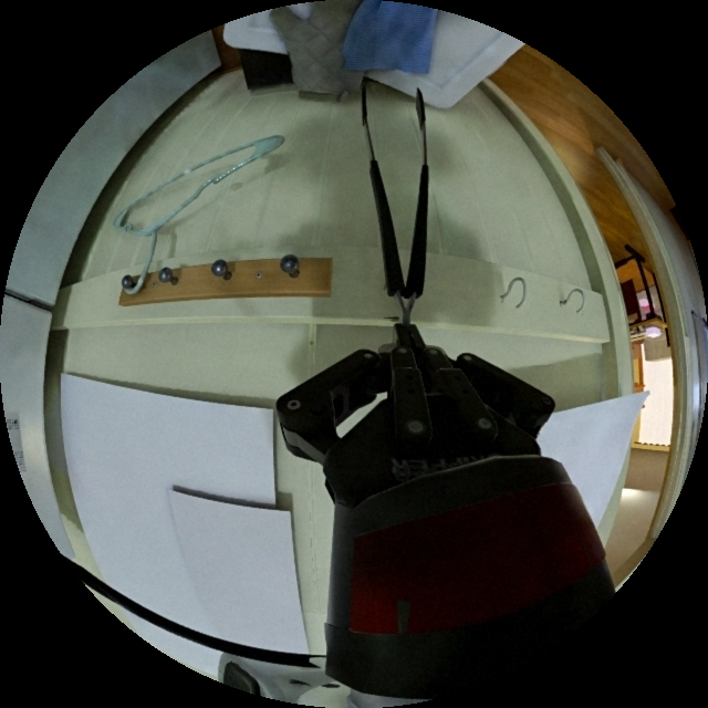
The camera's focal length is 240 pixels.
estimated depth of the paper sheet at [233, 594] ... 7.7 in.
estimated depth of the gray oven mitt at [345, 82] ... 11.7 in.
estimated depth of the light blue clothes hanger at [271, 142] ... 9.3 in.
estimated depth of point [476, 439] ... 2.8 in.
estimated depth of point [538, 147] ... 13.3 in.
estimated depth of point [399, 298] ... 6.3 in.
